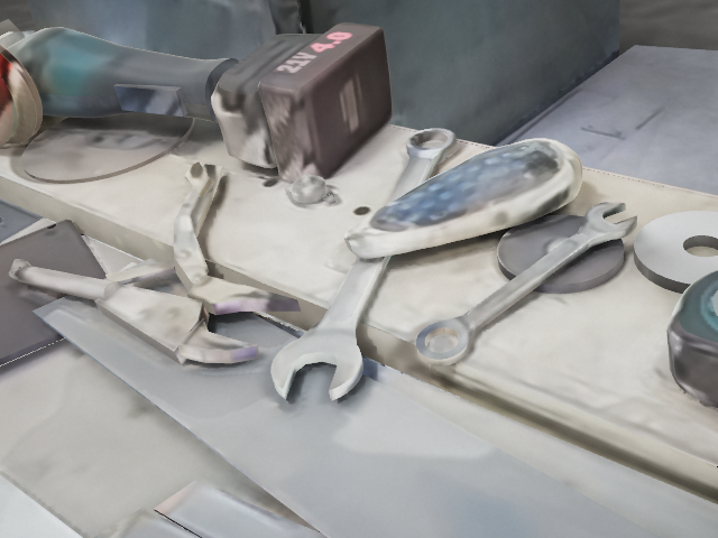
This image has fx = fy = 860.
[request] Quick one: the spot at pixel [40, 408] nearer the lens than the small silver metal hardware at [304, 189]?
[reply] yes
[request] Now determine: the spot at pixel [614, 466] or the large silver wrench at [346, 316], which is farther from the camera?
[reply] the large silver wrench at [346, 316]
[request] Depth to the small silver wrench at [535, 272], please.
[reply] 473 millimetres
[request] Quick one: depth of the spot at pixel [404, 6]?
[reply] 1750 millimetres
